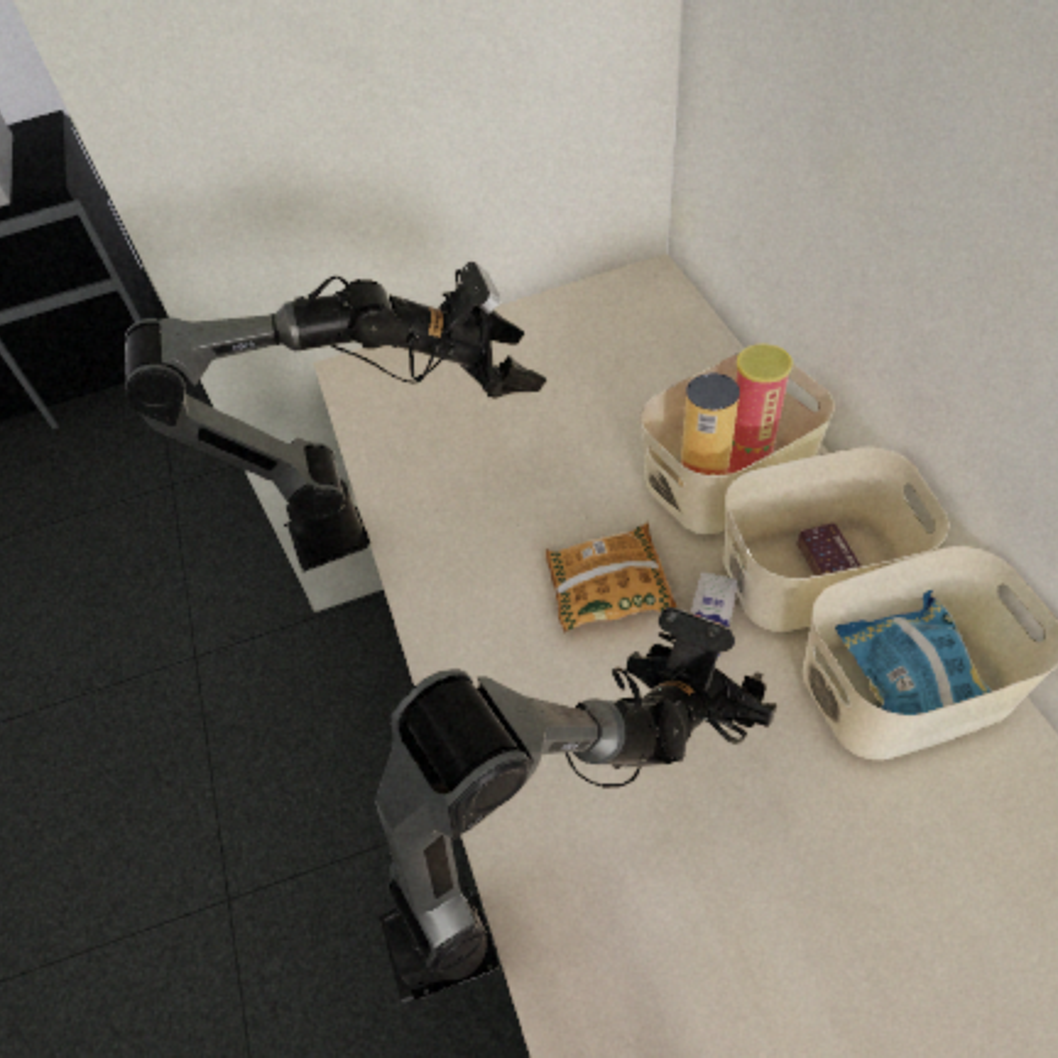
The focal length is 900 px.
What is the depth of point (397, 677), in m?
2.077
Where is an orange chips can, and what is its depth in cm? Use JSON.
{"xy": [709, 429], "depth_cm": 118.5}
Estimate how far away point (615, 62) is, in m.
1.384
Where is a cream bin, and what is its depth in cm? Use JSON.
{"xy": [1029, 660], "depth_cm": 103.5}
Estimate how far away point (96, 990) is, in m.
1.742
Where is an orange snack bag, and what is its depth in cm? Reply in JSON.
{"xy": [615, 576], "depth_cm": 122.0}
